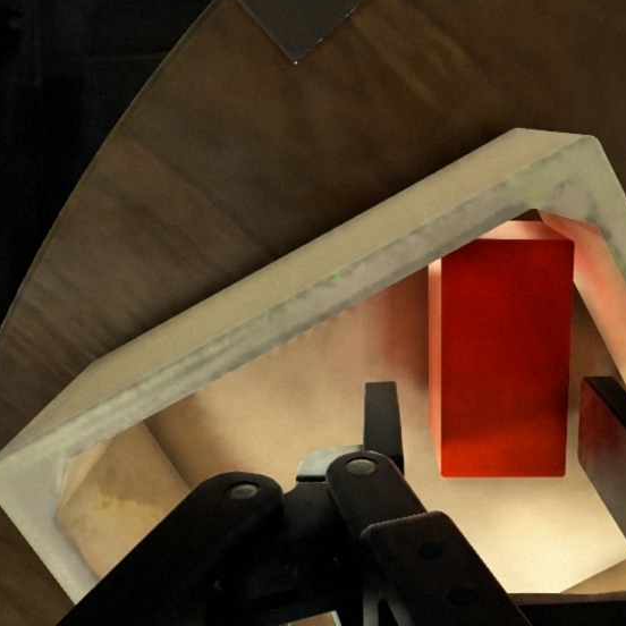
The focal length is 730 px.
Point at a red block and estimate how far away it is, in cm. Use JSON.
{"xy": [523, 302], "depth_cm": 16.1}
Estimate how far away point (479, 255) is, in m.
0.158
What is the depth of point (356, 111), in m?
0.186
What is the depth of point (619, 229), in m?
0.133
